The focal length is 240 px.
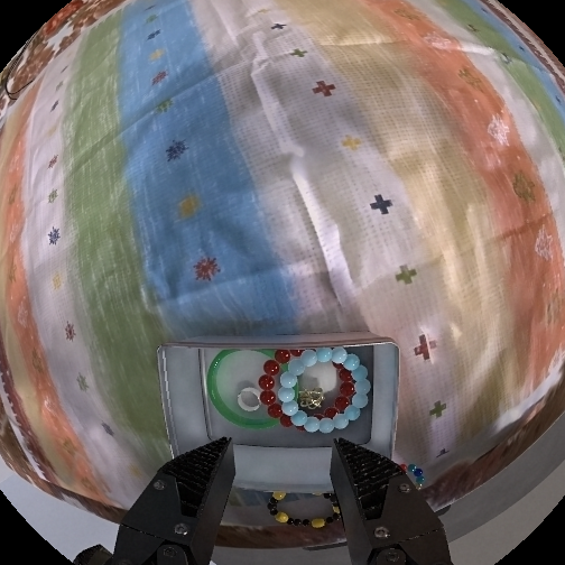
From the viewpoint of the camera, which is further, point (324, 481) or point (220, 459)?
point (324, 481)

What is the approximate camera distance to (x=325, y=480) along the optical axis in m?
0.127

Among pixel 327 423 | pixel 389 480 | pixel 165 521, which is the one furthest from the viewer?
pixel 327 423

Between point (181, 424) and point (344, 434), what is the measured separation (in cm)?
13.4

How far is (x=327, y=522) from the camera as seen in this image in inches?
6.45

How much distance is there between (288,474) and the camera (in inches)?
5.42

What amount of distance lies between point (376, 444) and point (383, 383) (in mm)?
58

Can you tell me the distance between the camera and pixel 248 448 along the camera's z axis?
0.176 metres

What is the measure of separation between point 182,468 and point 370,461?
0.081m

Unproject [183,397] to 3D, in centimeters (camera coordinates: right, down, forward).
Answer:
(-7.6, 8.8, 16.1)

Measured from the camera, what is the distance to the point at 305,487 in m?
0.123

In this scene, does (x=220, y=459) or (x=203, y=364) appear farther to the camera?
(x=203, y=364)

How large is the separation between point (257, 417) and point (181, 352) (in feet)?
0.281

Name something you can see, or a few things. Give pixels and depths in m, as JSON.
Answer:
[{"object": "green bangle", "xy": [212, 392], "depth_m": 0.182}, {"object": "light blue bead bracelet", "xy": [299, 420], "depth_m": 0.157}, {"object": "dark red bead bracelet", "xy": [264, 381], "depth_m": 0.168}]

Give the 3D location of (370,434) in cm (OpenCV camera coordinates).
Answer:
(7.5, 13.1, 17.1)

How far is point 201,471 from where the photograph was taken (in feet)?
0.240

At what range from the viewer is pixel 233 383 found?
0.192m

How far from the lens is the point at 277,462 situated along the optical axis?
155 millimetres
